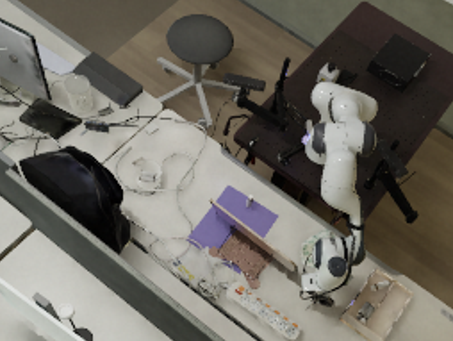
Query: How wide does the wooden tray at <375, 325> measure, in m? Format: JSON
Result: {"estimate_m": 0.19}
Query: Depth estimate for the dark flat slab at <107, 83>, please. Give it in m. Format: JSON
Result: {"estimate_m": 2.49}
